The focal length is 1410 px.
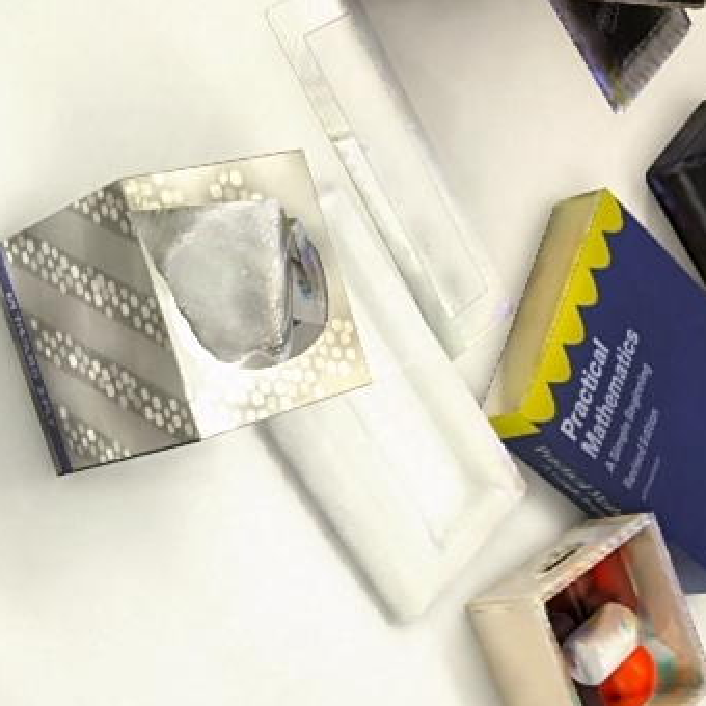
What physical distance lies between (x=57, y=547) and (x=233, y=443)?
4.86 inches

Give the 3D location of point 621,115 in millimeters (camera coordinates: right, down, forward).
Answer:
(200, -176, 1064)

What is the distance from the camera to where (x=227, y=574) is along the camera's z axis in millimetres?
764

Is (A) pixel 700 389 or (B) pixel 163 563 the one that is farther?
(A) pixel 700 389

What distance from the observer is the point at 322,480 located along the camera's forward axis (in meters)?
0.80

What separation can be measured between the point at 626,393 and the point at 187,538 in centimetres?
33.7

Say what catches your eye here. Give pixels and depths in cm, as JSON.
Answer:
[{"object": "gray tissue box", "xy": [233, 281], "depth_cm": 62.6}]

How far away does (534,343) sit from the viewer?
91.1cm

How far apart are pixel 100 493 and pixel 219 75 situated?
255 mm

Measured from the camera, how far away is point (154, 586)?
2.407ft

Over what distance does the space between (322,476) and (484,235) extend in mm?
234

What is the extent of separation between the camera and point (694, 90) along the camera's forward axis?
1131 mm

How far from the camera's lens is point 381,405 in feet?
2.74

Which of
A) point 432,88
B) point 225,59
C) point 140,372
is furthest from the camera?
point 432,88

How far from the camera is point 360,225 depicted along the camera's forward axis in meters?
0.84

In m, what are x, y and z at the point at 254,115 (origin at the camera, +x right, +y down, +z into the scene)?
(-0.056, -0.136, 0.837)

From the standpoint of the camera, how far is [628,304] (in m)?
0.95
